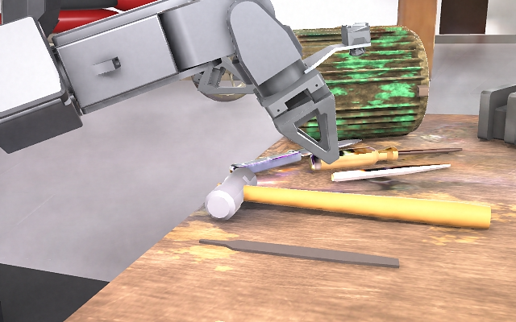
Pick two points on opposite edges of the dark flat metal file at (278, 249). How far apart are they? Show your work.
True size ≈ 19.8 cm
Edge pixels: (199, 241), (398, 263)
Size in pixels = √((398 − 199)² + (263 − 241)²) = 200 px
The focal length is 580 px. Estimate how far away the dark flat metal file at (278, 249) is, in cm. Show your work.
Distance from the camera = focal length × true size ÷ size in pixels = 580 × 19.8 ÷ 200 = 57.4 cm
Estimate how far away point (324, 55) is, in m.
0.606
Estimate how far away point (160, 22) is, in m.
0.555
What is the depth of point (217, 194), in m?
0.632
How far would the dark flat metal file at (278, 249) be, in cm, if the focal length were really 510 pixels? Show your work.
Distance from the camera = focal length × true size ÷ size in pixels = 510 × 19.8 ÷ 200 = 50.5 cm
